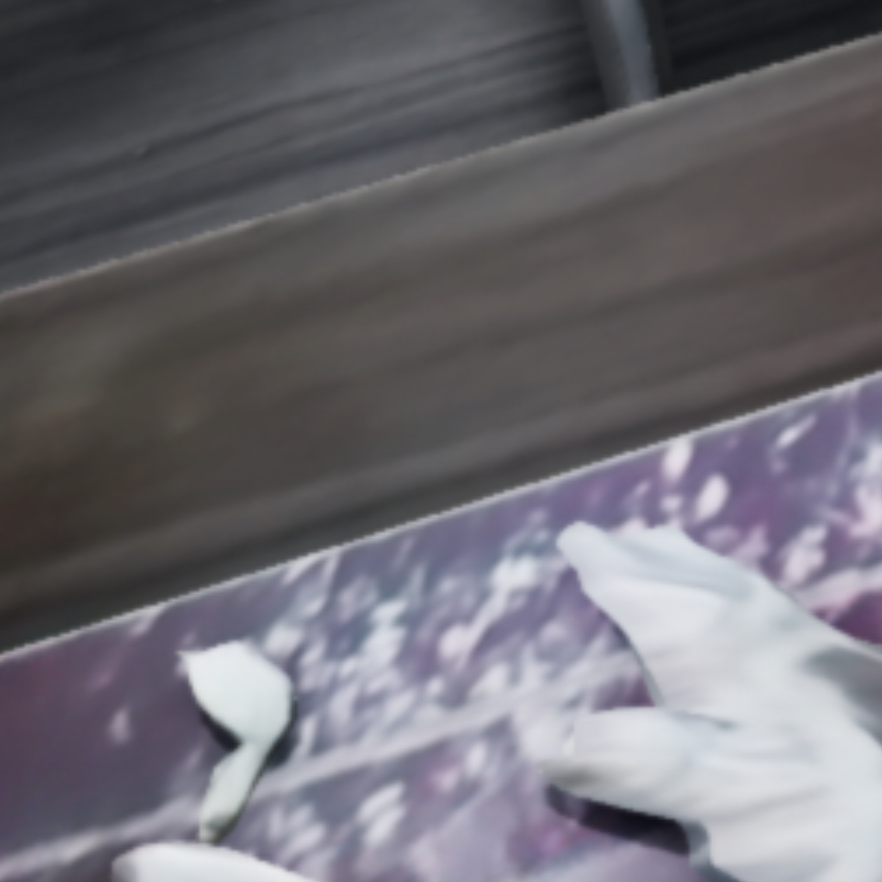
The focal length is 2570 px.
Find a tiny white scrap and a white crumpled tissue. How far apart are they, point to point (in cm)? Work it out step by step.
Tiny white scrap: at (225, 691), depth: about 31.4 cm
White crumpled tissue: at (754, 771), depth: about 29.3 cm
Offset across the image: about 6.2 cm
Depth offset = 31.4 - 29.3 = 2.1 cm
Straight-line distance = sqrt(offset across the image^2 + depth offset^2) = sqrt(6.2^2 + 2.1^2) = 6.5 cm
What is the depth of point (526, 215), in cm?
36.8
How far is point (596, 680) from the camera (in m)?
0.315
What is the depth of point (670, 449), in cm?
33.6
